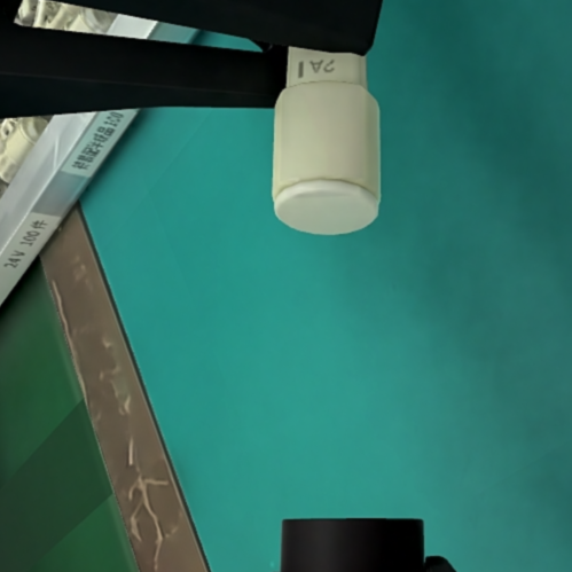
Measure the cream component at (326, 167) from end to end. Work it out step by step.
Physical size ≈ 3.3 cm
Edge pixels: (324, 234), (330, 52)
Size in pixels = sqrt((330 - 324)^2 + (234 - 52)^2) = 182 px
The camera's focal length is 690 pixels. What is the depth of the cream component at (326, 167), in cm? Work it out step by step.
Depth = focal length * physical size / size in pixels = 690 * 3.3 / 182 = 12.5 cm
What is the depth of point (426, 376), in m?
0.232
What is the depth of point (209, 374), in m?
0.301
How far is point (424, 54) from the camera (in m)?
0.237
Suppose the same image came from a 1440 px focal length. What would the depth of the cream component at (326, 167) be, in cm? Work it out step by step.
Depth = focal length * physical size / size in pixels = 1440 * 3.3 / 182 = 26.1 cm
